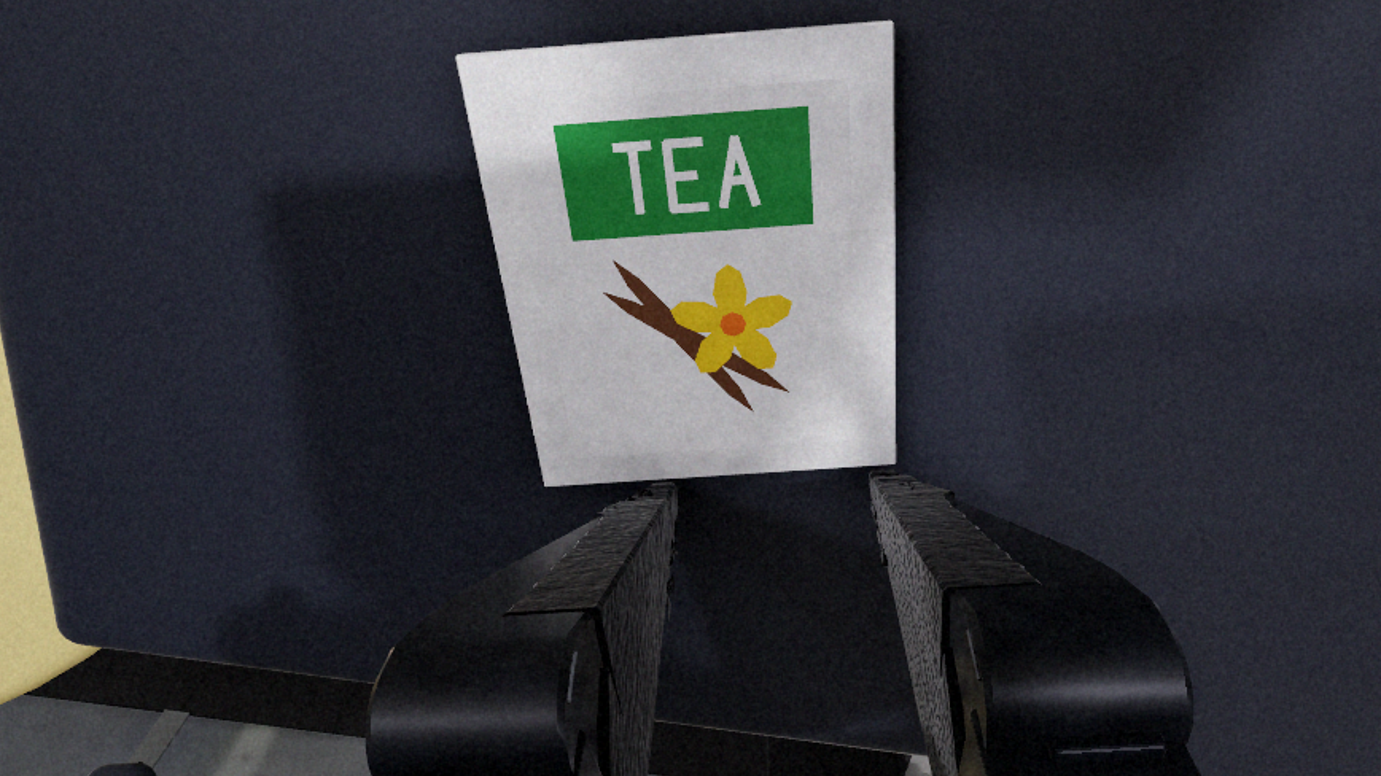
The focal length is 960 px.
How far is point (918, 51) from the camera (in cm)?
14.3
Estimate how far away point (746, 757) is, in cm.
141.1
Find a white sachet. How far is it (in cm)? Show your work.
Position in the image: (704, 334)
Edges: (674, 36), (708, 476)
Apparent size = sqrt((708 - 674)**2 + (476 - 36)**2) = 441 px
Physical size ~ 7.4 cm
Distance = focal length * physical size / apparent size = 960 * 7.4 / 441 = 16.1 cm
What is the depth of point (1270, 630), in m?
0.20
